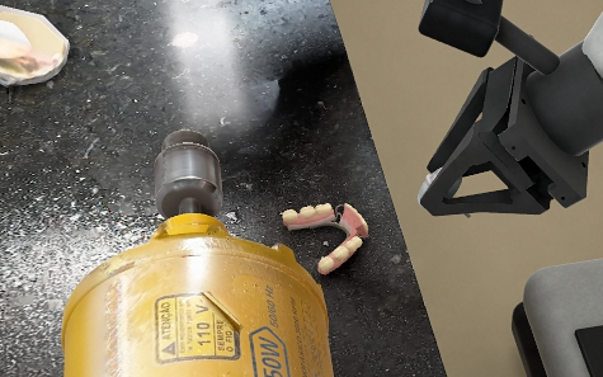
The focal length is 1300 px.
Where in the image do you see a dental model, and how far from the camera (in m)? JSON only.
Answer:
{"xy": [26, 48], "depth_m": 1.023}

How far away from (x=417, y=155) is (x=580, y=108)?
4.872 ft

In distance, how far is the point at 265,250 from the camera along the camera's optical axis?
66.2 cm

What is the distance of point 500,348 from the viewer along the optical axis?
1.909 m

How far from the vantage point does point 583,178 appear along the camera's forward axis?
2.464ft

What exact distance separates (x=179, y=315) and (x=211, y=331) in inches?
0.72

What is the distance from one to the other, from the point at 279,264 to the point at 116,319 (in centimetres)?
8.7

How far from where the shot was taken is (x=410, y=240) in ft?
6.804

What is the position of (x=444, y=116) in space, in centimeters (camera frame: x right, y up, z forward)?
(25.3, 12.8, 227.8)

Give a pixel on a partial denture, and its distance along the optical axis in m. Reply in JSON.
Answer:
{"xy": [325, 216], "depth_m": 0.892}

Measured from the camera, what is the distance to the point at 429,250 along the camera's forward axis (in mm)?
2056

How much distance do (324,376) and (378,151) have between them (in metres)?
1.597

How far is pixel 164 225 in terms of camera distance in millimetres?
734

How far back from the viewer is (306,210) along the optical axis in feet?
2.925

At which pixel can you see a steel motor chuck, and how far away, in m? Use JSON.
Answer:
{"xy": [175, 180], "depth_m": 0.756}

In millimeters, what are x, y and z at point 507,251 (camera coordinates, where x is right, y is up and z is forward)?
(327, -101, 2043)

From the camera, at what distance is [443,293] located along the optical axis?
199.1cm
